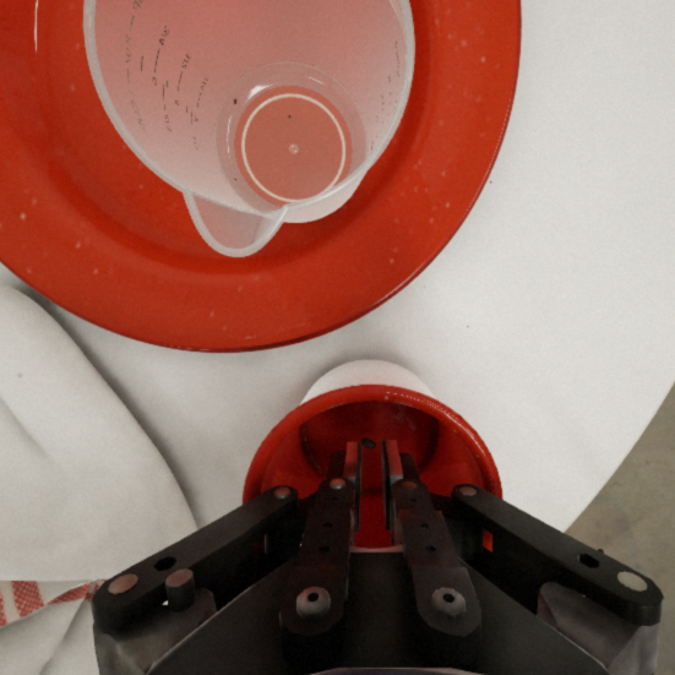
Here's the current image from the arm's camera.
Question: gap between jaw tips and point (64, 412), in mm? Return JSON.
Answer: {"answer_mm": 150}

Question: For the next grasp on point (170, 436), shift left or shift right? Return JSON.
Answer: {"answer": "left"}

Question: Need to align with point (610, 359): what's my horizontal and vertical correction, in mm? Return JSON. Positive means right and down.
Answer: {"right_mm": 132, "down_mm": -39}

